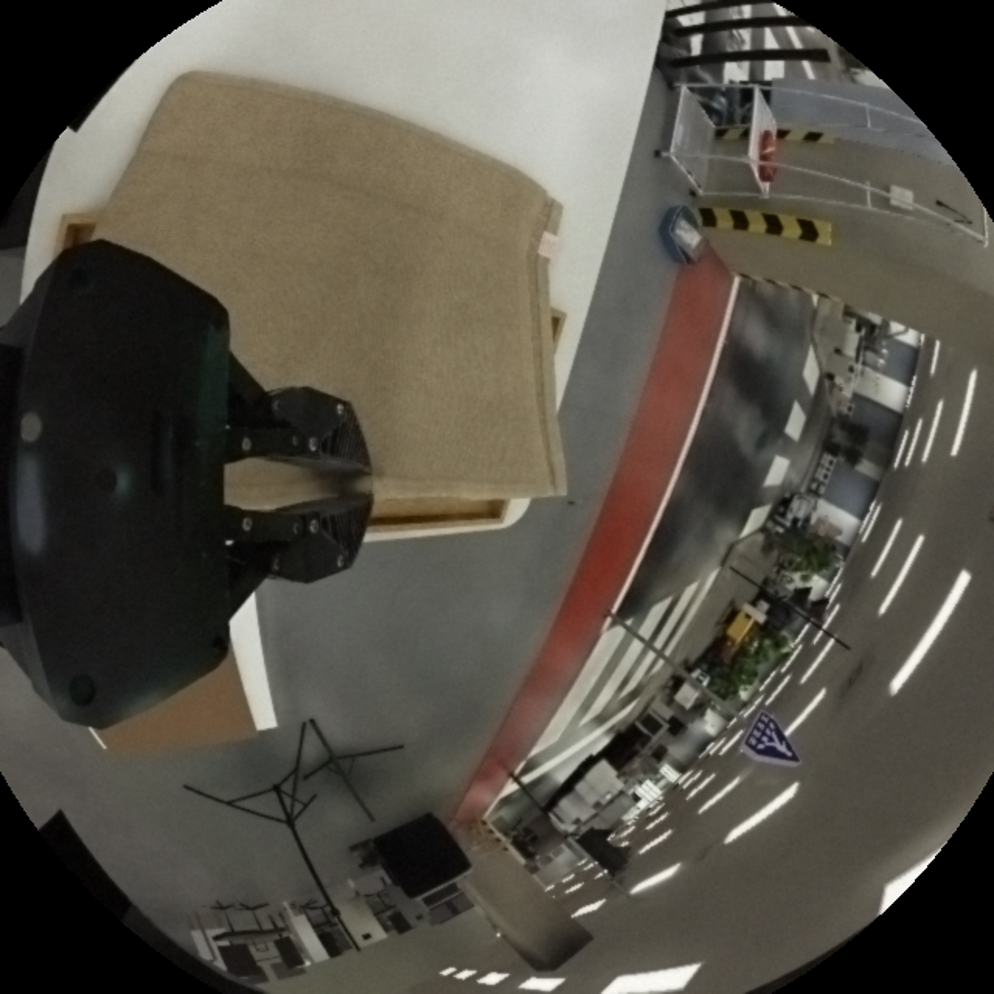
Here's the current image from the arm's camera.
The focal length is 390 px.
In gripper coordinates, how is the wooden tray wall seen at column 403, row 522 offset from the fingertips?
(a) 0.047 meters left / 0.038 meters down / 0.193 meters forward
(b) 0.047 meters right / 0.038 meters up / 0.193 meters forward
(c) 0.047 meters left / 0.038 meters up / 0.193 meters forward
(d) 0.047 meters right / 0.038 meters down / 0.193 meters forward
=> (a) 0.047 meters left / 0.038 meters down / 0.193 meters forward
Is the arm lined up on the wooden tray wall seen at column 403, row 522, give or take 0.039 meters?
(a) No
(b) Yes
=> (a) No
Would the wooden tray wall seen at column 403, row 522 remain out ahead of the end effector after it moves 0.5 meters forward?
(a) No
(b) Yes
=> (a) No
